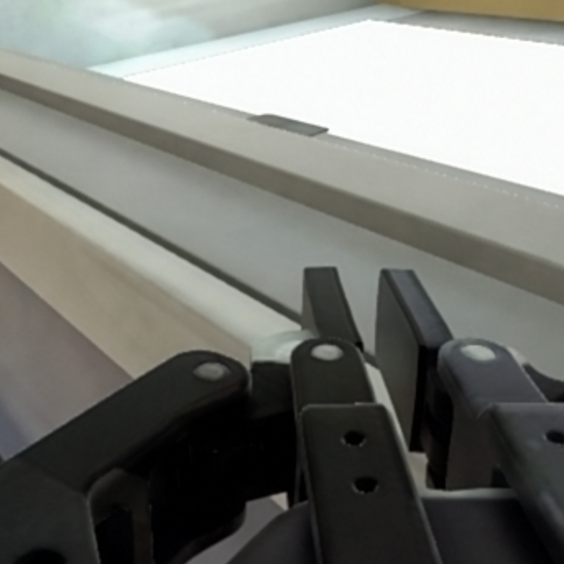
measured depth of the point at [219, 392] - 5 inches
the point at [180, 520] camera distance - 5 inches
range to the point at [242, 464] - 5 inches
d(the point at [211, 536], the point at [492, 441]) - 2 inches
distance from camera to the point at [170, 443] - 4 inches
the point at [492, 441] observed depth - 4 inches
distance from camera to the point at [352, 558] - 3 inches
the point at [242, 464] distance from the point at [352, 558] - 2 inches
